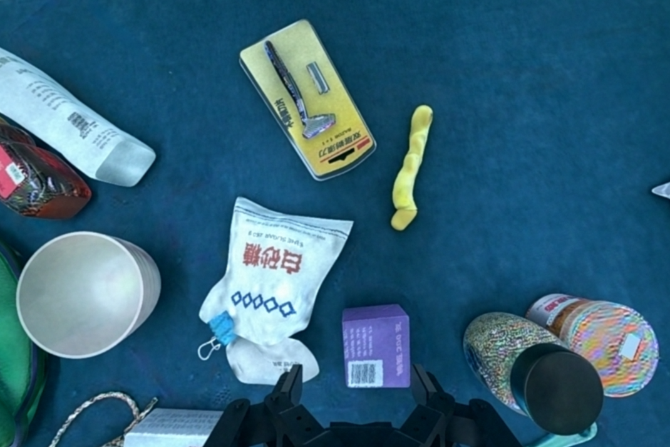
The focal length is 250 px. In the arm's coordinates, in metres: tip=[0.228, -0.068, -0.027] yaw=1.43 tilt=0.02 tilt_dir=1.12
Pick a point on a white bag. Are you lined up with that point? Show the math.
White bag: at (298, 255)
Spot straight below the gripper: (353, 342)
Offset right in the image: about -0.056 m
Offset up in the image: about 0.087 m
Image right, in the arm's axes = (cos(yaw), sin(yaw)) = (cos(1.43), sin(1.43)) = (0.140, 0.990)
Image up, in the arm's axes = (-sin(yaw), cos(yaw)) = (-0.990, 0.140)
Move = offset right * image right + offset up * image up = -0.056 * (0.140, 0.990) + 0.087 * (-0.990, 0.140) = (-0.094, -0.043) m
Target = tip + move = (0.228, -0.068) + (-0.094, -0.043) = (0.134, -0.111) m
Length of the move = sqrt((-0.094)^2 + (-0.043)^2) = 0.103 m
Lined up (within 0.02 m)? 0.103 >= 0.02, so no
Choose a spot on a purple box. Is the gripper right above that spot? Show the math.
Purple box: at (384, 337)
Spot straight below the gripper: (353, 342)
Offset right in the image: about 0.031 m
Offset up in the image: about 0.004 m
Image right, in the arm's axes = (cos(yaw), sin(yaw)) = (cos(1.43), sin(1.43)) = (0.140, 0.990)
Image up, in the arm's axes = (-sin(yaw), cos(yaw)) = (-0.990, 0.140)
Move = offset right * image right + offset up * image up = 0.031 * (0.140, 0.990) + 0.004 * (-0.990, 0.140) = (0.000, 0.031) m
Target = tip + move = (0.228, -0.068) + (0.000, 0.031) = (0.228, -0.037) m
Length of the move = sqrt(0.000^2 + 0.031^2) = 0.031 m
Lined up (within 0.02 m)? 0.031 >= 0.02, so no
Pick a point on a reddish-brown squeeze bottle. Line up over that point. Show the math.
Reddish-brown squeeze bottle: at (3, 154)
Spot straight below the gripper: (353, 342)
Offset right in the image: about -0.358 m
Offset up in the image: about 0.189 m
Image right, in the arm's axes = (cos(yaw), sin(yaw)) = (cos(1.43), sin(1.43)) = (0.140, 0.990)
Image up, in the arm's axes = (-sin(yaw), cos(yaw)) = (-0.990, 0.140)
Move = offset right * image right + offset up * image up = -0.358 * (0.140, 0.990) + 0.189 * (-0.990, 0.140) = (-0.237, -0.328) m
Target = tip + move = (0.228, -0.068) + (-0.237, -0.328) = (-0.009, -0.396) m
Length of the move = sqrt((-0.237)^2 + (-0.328)^2) = 0.405 m
Lined up already (within 0.02 m)? 0.405 >= 0.02, so no
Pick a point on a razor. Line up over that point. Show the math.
Razor: at (287, 74)
Spot straight below the gripper: (353, 342)
Offset right in the image: about -0.077 m
Offset up in the image: about 0.293 m
Image right, in the arm's axes = (cos(yaw), sin(yaw)) = (cos(1.43), sin(1.43)) = (0.140, 0.990)
Image up, in the arm's axes = (-sin(yaw), cos(yaw)) = (-0.990, 0.140)
Move = offset right * image right + offset up * image up = -0.077 * (0.140, 0.990) + 0.293 * (-0.990, 0.140) = (-0.301, -0.035) m
Target = tip + move = (0.228, -0.068) + (-0.301, -0.035) = (-0.073, -0.103) m
Length of the move = sqrt((-0.301)^2 + (-0.035)^2) = 0.303 m
Lined up already (within 0.02 m)? 0.303 >= 0.02, so no
